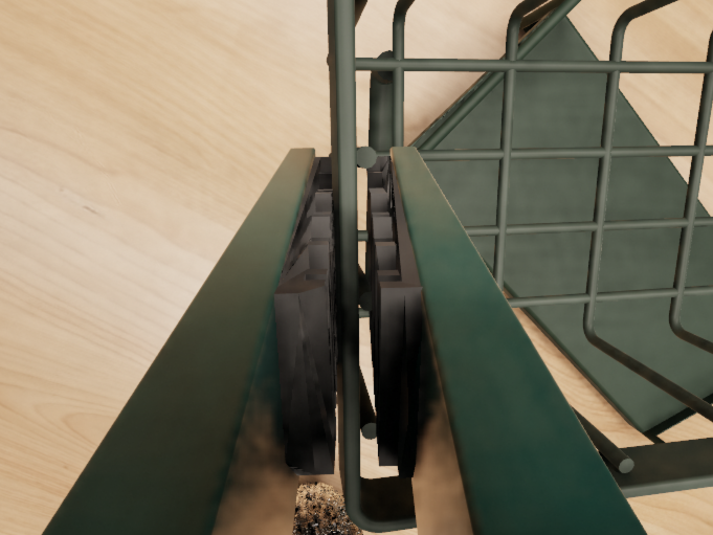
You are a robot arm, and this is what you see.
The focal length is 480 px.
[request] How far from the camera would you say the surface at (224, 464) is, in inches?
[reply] About 1.0 inches from the camera.
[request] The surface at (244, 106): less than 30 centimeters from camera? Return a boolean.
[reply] true
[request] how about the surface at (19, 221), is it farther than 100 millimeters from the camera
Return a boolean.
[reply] true
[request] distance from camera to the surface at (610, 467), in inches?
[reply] 3.1 inches, roughly.
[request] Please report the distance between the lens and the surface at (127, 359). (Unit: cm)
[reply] 24.9 centimeters.
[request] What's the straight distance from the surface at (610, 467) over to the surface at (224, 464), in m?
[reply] It's about 0.077 meters.
